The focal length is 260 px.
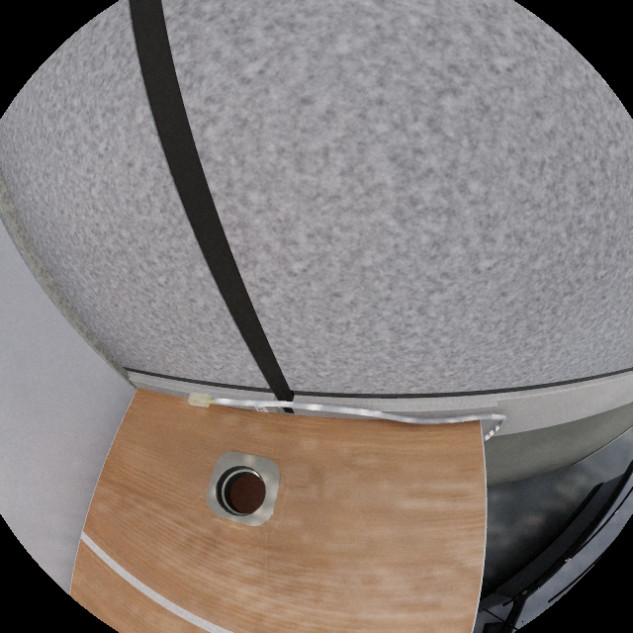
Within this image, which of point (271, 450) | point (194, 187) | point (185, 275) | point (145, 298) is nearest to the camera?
point (194, 187)

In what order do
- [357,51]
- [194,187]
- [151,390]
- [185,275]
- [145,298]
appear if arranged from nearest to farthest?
[357,51] → [194,187] → [185,275] → [145,298] → [151,390]

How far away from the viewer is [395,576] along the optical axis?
0.127 meters

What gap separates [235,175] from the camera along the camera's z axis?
0.355 feet

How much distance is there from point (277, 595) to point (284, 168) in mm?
308

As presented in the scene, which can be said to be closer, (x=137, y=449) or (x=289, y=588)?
(x=289, y=588)

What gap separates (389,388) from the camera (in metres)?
0.218

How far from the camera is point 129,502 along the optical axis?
7.37 inches

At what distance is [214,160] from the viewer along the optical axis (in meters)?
0.103

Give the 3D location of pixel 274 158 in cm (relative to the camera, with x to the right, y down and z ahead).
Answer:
(-1.9, -7.2, 10.1)

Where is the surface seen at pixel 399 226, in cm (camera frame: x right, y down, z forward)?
(4.0, -4.4, 11.6)

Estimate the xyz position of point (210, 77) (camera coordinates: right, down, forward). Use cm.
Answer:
(-4.8, -10.7, 7.2)

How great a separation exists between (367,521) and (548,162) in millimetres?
279

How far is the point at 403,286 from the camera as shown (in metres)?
0.141

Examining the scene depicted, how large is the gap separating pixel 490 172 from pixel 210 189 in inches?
5.43

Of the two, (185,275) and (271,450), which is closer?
(185,275)

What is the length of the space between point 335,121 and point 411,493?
0.885ft

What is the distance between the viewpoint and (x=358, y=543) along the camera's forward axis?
0.156m

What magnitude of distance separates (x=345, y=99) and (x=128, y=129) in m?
0.118

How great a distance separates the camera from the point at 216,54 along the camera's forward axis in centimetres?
6.4

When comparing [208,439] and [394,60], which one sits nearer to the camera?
[394,60]

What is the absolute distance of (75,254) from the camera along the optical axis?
15.9 centimetres

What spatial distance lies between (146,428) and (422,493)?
1.081 ft
